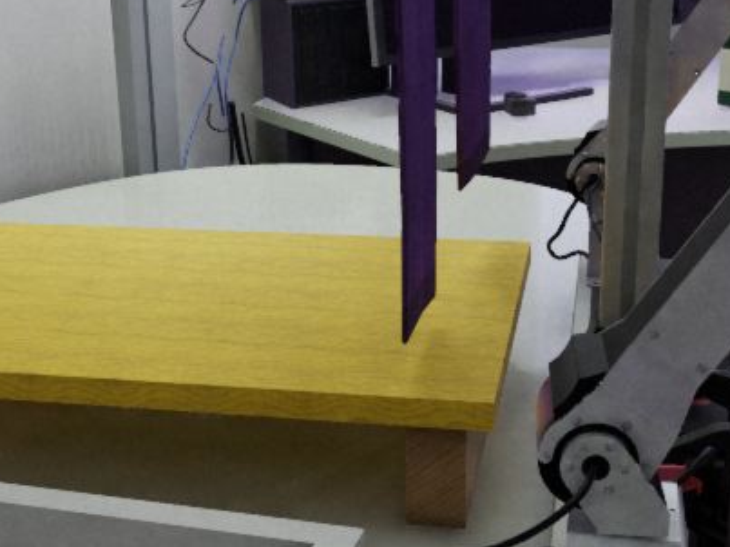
Question: How far off is the spot at pixel (533, 82) from the board near (67, 319) in m? Reply in plain English.
Answer: It comes to 1.867 metres.

Question: Tell me how far into the scene the board near (67, 319) sits, measured from the camera. Answer in m. Reply in plain English.
Answer: Approximately 0.933 metres.

Question: How far is it from the spot at pixel (93, 13) over to the trousers near (417, 259) in m? Reply in plain English.
Answer: Around 1.073 metres, point to point.

Question: depth from camera for the trousers near (417, 259)
Answer in m. Reply in plain English.
Answer: Close to 0.838 metres.

Question: i need the depth for the spot at pixel (339, 430)
Answer in m. Reply in plain English.
Answer: Estimated at 0.979 metres.

